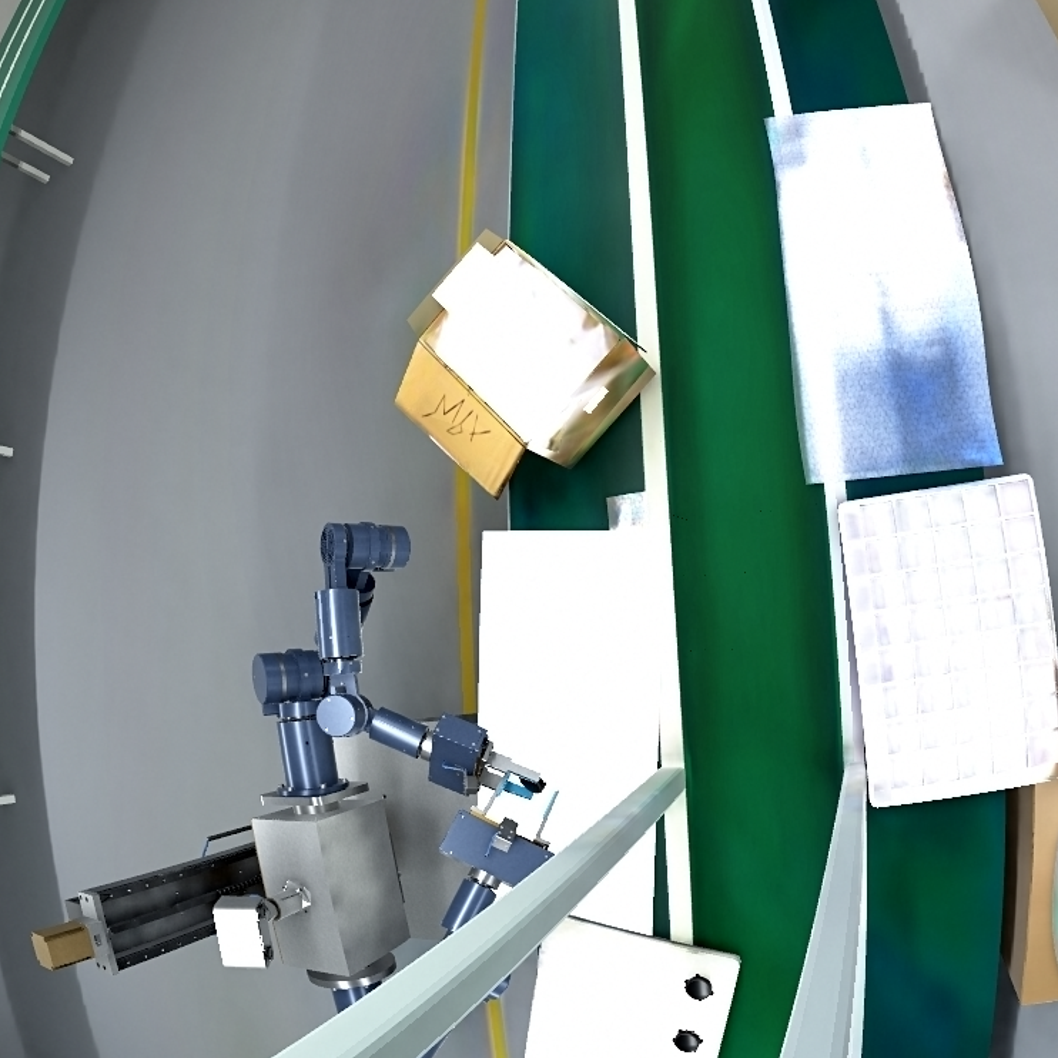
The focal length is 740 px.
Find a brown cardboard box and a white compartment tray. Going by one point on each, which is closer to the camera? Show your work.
Brown cardboard box: at (432, 394), depth ≈ 118.8 cm
White compartment tray: at (983, 562), depth ≈ 105.0 cm
Comparison: 105.0 < 118.8
Answer: white compartment tray
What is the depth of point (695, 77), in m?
1.344
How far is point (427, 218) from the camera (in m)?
2.272
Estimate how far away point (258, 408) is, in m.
2.377
